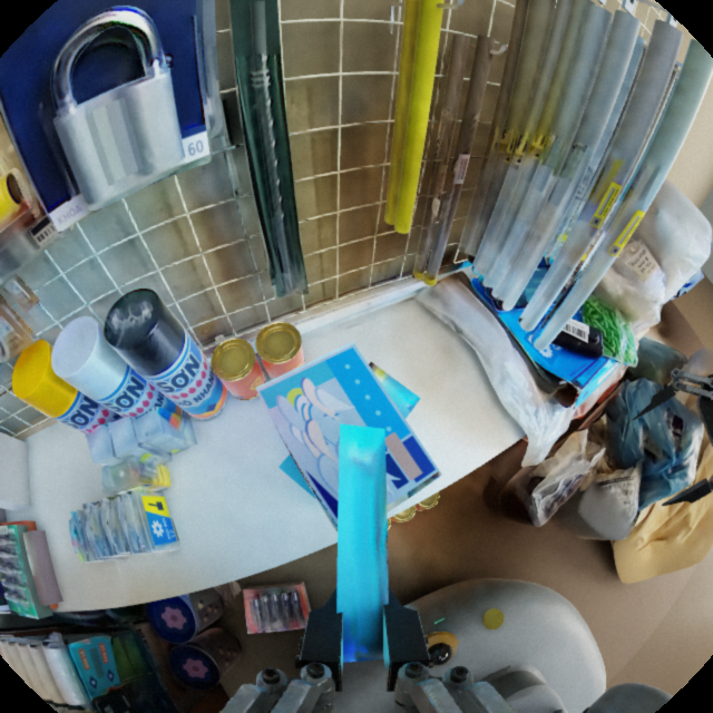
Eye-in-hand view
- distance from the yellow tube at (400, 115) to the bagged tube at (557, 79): 152mm
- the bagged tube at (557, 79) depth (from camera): 164mm
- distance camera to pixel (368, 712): 267mm
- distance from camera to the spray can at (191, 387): 308mm
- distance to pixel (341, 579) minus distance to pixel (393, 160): -157mm
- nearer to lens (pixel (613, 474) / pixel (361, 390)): pixel (361, 390)
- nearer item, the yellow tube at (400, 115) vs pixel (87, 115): pixel (87, 115)
